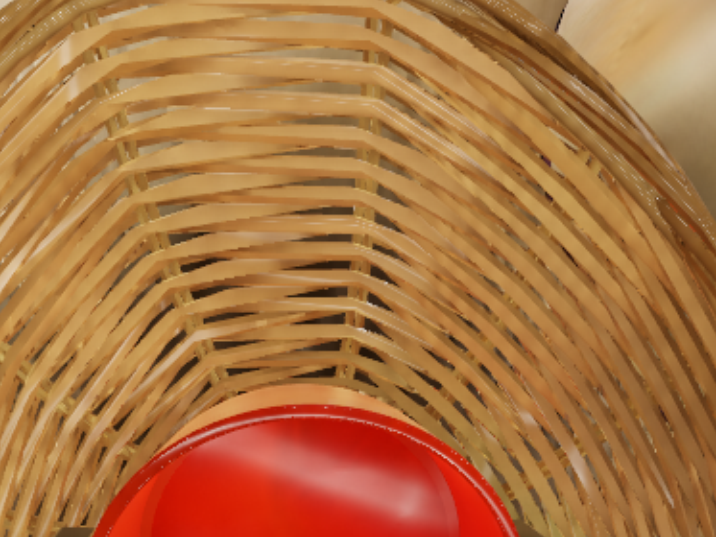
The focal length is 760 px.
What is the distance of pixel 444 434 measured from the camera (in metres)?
0.136

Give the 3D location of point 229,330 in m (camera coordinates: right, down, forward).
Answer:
(-0.022, 0.011, 0.128)

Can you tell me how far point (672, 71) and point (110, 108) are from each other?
0.088m

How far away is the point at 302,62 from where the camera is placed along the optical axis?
101 mm

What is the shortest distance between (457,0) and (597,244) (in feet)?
0.123

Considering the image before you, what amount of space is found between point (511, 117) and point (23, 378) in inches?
3.31

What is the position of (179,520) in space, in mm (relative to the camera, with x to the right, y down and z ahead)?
(-29, 43, 121)

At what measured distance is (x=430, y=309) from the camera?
4.86 inches

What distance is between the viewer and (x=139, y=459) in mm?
129

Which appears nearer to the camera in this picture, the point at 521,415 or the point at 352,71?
the point at 352,71

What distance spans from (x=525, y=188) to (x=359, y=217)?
28 mm

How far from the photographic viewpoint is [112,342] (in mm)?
120

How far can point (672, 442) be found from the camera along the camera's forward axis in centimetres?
10.6

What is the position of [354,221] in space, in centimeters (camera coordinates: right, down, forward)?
(-0.1, -0.7, 11.7)

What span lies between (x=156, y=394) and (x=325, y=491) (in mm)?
34

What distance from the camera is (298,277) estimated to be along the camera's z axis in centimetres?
12.4

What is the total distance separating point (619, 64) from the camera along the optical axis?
12.9cm

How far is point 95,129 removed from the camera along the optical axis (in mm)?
105

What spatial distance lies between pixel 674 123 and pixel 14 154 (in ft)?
0.334
